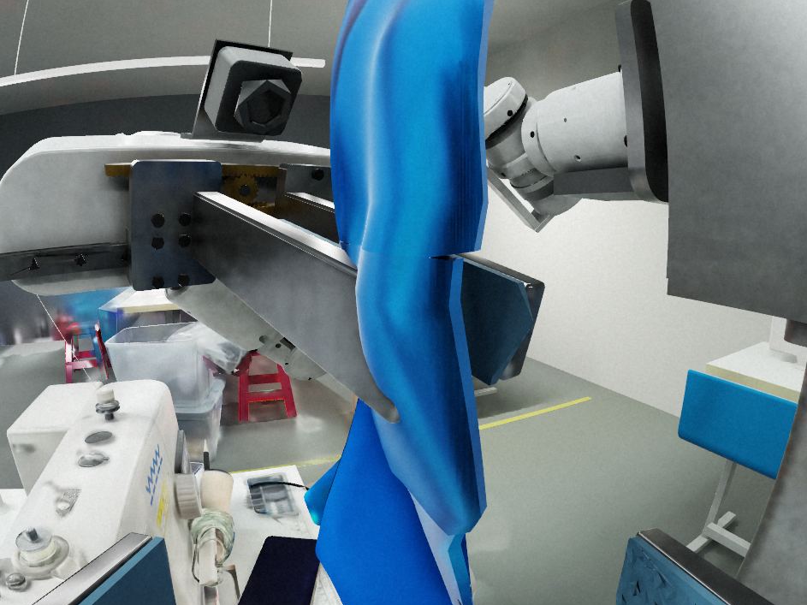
Give the lateral move that would center the gripper on the blue cloth at (382, 528).
Answer:
It comes to 0.3 centimeters to the left.
Work out how much the end effector should move sideways and vertically to point at the surface at (353, 564).
Answer:
Translate 0.9 centimeters to the left and 0.1 centimeters up.
the move, not forward, that aims the claw at the surface at (340, 527)?
Answer:
The move is 1.2 centimeters to the left and 1.0 centimeters up.
